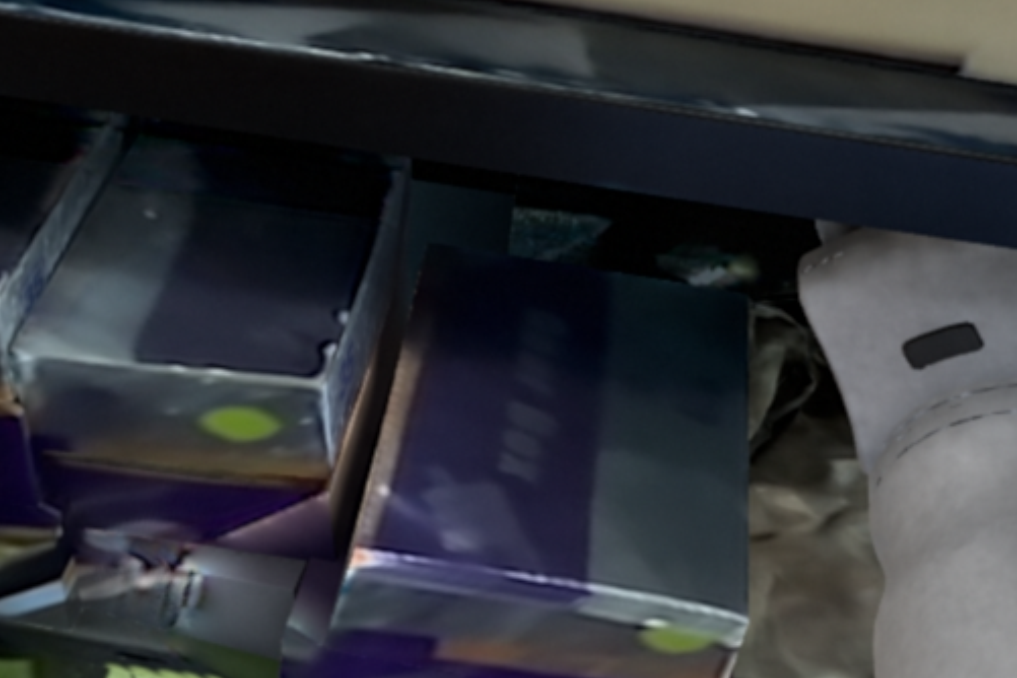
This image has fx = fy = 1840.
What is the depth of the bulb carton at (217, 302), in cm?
57.1
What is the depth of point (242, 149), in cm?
62.4
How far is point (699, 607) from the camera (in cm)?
51.6
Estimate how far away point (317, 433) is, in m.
0.538
